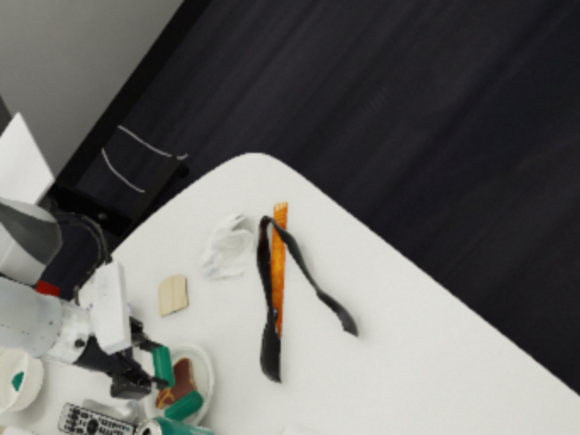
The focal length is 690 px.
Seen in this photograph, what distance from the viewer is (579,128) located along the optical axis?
1.70 m

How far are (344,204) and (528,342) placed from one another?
0.65 metres

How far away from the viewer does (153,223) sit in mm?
1284

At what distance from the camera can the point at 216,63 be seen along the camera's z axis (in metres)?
2.65

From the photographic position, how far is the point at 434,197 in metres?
1.85

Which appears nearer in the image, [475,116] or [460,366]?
[460,366]

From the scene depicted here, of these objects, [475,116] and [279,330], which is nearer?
[279,330]

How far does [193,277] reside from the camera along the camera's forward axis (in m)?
1.16

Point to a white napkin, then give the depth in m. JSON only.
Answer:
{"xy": [220, 252], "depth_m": 1.127}

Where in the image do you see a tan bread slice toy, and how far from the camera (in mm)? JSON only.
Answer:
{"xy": [176, 296], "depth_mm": 1160}

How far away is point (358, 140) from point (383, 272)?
1.18 metres

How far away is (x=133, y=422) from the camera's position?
111.3 cm

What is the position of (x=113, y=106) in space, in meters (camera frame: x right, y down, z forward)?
(-0.745, -0.469, 2.841)

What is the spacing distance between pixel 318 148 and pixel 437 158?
40.6 cm

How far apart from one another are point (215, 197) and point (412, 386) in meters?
0.51

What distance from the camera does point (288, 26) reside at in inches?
97.63

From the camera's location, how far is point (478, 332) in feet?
2.76

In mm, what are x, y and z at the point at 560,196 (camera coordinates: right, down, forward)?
(605, -45, 1663)

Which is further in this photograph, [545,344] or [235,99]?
[235,99]
